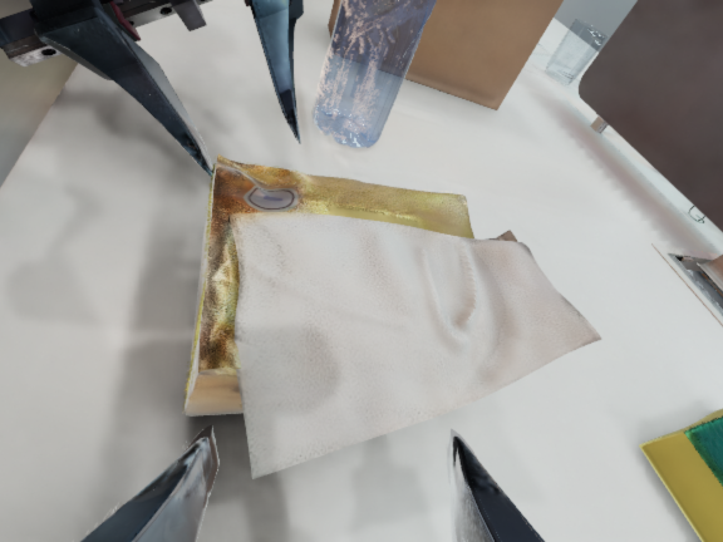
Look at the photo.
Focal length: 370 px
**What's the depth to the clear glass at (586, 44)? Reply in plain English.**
Measured from the camera, the clear glass at (586, 44) is 70.7 centimeters away.

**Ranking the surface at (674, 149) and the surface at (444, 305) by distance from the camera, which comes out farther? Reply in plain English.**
Of the surface at (674, 149) and the surface at (444, 305), the one farther from the camera is the surface at (674, 149).

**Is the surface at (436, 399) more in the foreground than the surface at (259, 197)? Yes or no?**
yes

